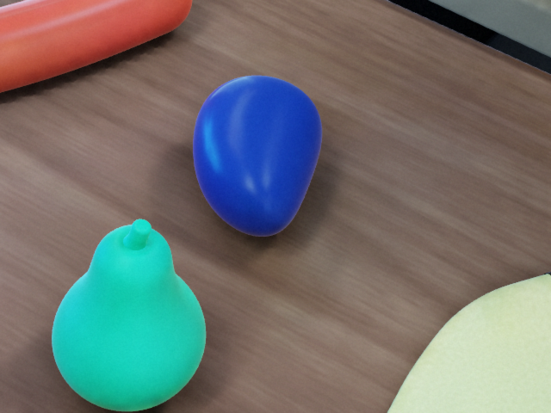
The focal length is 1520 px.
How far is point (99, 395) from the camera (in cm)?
40.1
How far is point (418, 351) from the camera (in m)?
0.442
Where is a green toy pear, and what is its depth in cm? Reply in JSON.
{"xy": [136, 354], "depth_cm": 39.5}
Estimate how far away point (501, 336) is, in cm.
44.5
